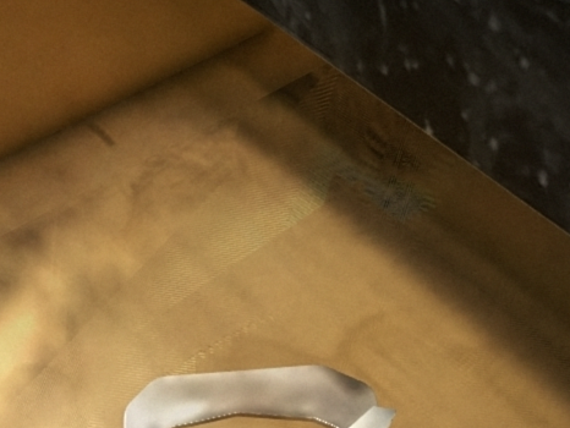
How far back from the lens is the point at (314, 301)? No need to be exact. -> 27 centimetres.
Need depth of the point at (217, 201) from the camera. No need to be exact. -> 30 centimetres.
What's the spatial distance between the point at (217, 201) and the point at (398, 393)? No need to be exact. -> 10 centimetres.
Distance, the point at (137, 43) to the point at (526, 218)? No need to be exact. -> 16 centimetres.
